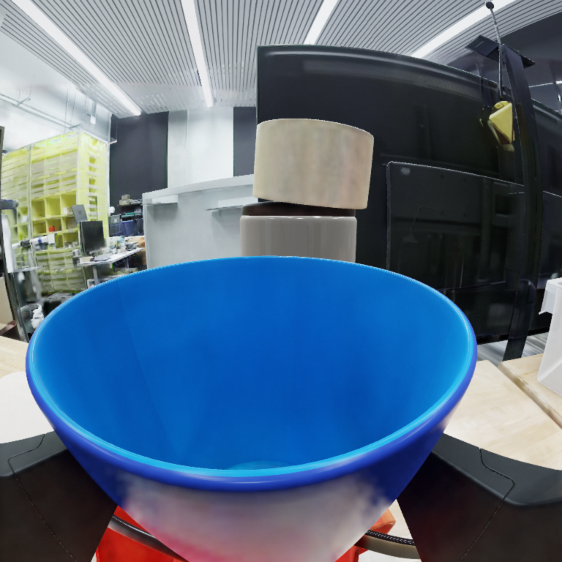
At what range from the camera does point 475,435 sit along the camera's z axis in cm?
22.2

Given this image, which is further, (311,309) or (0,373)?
(0,373)

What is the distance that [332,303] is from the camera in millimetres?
86

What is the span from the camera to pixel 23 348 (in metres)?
0.37

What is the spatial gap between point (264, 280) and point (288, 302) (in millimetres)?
11

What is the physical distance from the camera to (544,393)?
0.25m

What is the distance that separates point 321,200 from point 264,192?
29 millimetres

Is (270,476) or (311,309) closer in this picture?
(270,476)

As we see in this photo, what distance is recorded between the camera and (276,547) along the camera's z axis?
0.02 meters

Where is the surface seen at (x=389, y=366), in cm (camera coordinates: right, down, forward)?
(2.9, 2.3, 6.7)

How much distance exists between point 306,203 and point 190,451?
0.376ft

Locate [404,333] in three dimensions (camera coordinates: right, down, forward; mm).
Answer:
(31, 13, 63)

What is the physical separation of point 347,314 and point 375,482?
66mm

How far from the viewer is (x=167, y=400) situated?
0.259 feet

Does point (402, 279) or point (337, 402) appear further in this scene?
point (337, 402)

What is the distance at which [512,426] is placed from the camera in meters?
0.22

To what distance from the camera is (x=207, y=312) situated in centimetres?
8.9
